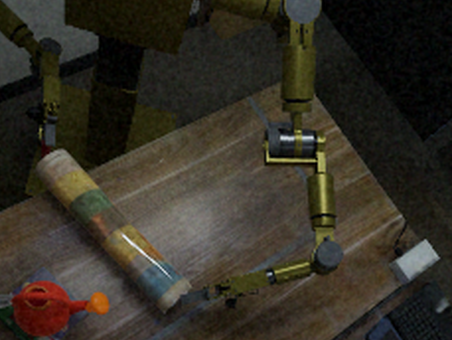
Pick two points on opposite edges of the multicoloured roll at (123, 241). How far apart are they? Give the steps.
Actual size ≈ 47.8 cm
Endpoints: (45, 157), (178, 300)
Size in pixels = √((178 − 45)² + (300 − 157)²) = 195 px
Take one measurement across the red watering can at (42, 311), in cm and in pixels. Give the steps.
Actual size ≈ 12.1 cm
Endpoints: (42, 281), (42, 336)
Size in pixels = 336 − 281 = 55 px
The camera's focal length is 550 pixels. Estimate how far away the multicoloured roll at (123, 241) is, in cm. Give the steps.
Depth = focal length × actual size / size in pixels = 550 × 47.8 / 195 = 134.8 cm
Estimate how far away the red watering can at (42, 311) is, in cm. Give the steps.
Depth = focal length × actual size / size in pixels = 550 × 12.1 / 55 = 121.0 cm
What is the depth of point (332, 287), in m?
1.548
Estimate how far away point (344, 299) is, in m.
1.546
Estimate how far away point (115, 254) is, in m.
1.330
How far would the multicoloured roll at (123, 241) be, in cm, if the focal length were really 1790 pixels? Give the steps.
Depth = focal length × actual size / size in pixels = 1790 × 47.8 / 195 = 438.8 cm
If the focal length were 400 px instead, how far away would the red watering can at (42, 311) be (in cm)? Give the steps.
Depth = focal length × actual size / size in pixels = 400 × 12.1 / 55 = 88.0 cm
